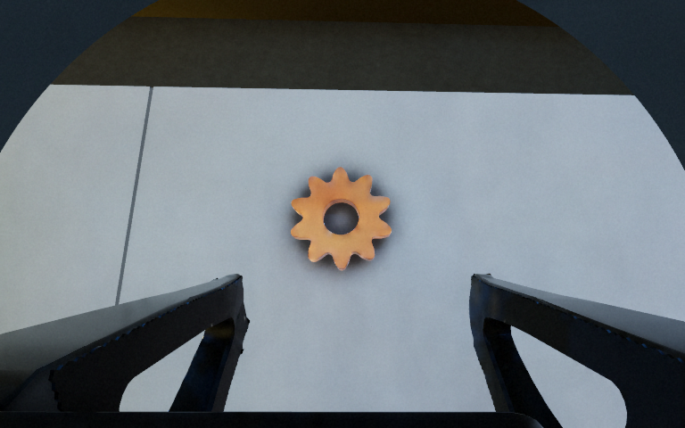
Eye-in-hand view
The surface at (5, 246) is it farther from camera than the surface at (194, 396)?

yes

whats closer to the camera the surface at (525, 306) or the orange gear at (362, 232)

the surface at (525, 306)

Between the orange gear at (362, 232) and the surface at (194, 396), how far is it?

approx. 13.3 cm

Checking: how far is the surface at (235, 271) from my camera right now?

approx. 21.8 cm

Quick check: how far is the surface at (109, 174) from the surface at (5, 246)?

approx. 6.9 cm

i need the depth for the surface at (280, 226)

approx. 22.3 cm

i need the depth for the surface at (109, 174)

approx. 23.3 cm

